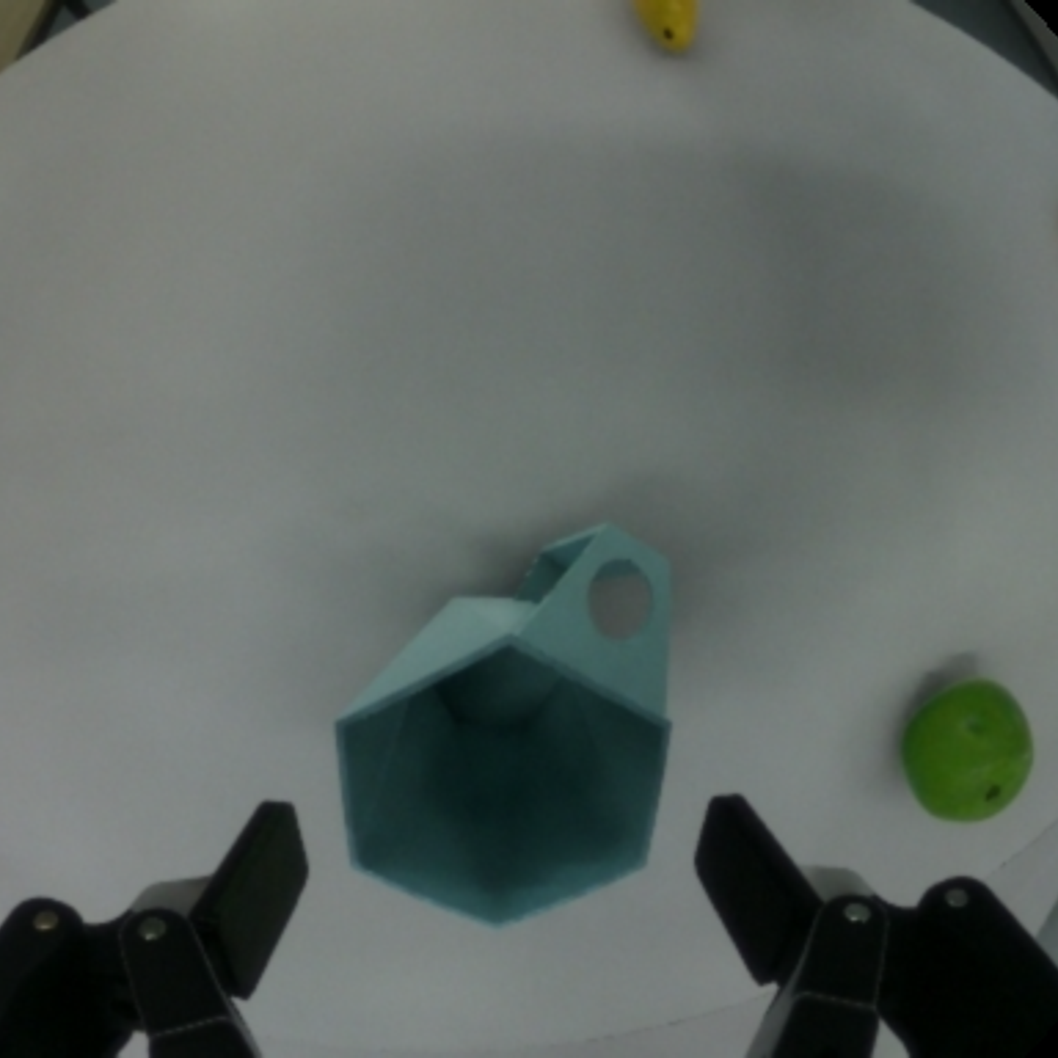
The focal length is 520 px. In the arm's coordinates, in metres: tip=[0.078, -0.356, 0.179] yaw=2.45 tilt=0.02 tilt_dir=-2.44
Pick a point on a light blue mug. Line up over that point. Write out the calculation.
Light blue mug: pixel (442, 794)
Going straight down, the gripper lands at: (492, 667)
Offset right in the picture: about -0.017 m
Offset up in the picture: about -0.027 m
Picture right, in the arm's axes = (cos(yaw), sin(yaw)) = (cos(2.45), sin(2.45)) = (-0.770, 0.638)
Picture up, in the arm's axes = (-sin(yaw), cos(yaw)) = (-0.638, -0.770)
Move = offset right * picture right + offset up * picture up = -0.017 * (-0.770, 0.638) + (-0.027) * (-0.638, -0.770) = (0.030, 0.010) m
Goal = tip + move = (0.078, -0.356) + (0.030, 0.010) = (0.108, -0.346) m
Distance to move = sqrt(0.030^2 + 0.010^2) = 0.032 m
Lined up before moving (within 0.02 m)? 0.032 >= 0.02, so no
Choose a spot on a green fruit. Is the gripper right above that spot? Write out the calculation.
Green fruit: pixel (960, 737)
Going straight down, the gripper lands at: (492, 667)
Offset right in the picture: about 0.233 m
Offset up in the picture: about -0.043 m
Picture right, in the arm's axes = (cos(yaw), sin(yaw)) = (cos(2.45), sin(2.45)) = (-0.770, 0.638)
Picture up, in the arm's axes = (-sin(yaw), cos(yaw)) = (-0.638, -0.770)
Move = offset right * picture right + offset up * picture up = 0.233 * (-0.770, 0.638) + (-0.043) * (-0.638, -0.770) = (-0.152, 0.182) m
Goal = tip + move = (0.078, -0.356) + (-0.152, 0.182) = (-0.074, -0.174) m
Distance to move = sqrt((-0.152)^2 + 0.182^2) = 0.237 m
Lined up (within 0.02 m)? 0.237 >= 0.02, so no
